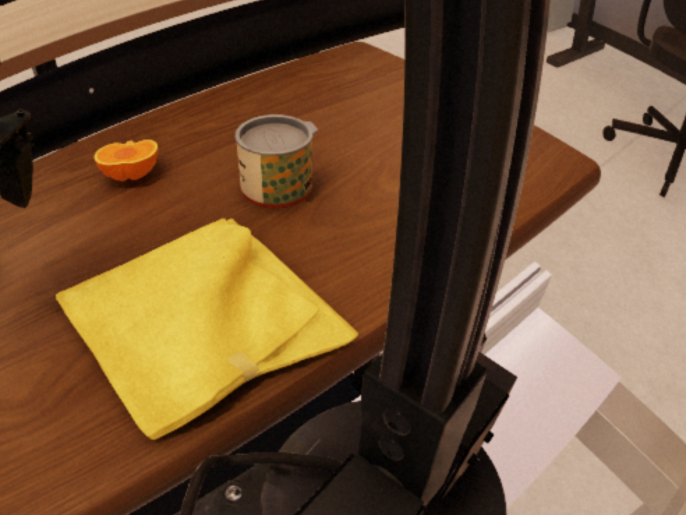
Report the depth value at the yellow cloth at (253, 317).
Answer:
37 centimeters.
Give an estimate of the distance between pixel (667, 459) and the orange toy pumpkin at (130, 166).
Answer:
50 centimeters.
Tell me how far into the scene the orange toy pumpkin at (130, 166) sits, measured from the camera.
Answer:
47 centimeters.
Next, the distance between the yellow cloth at (253, 317) and pixel (317, 176).
Answer:
18 centimeters.
Straight-line distance, pixel (412, 14) to pixel (11, 380)?
Answer:
36 centimeters.
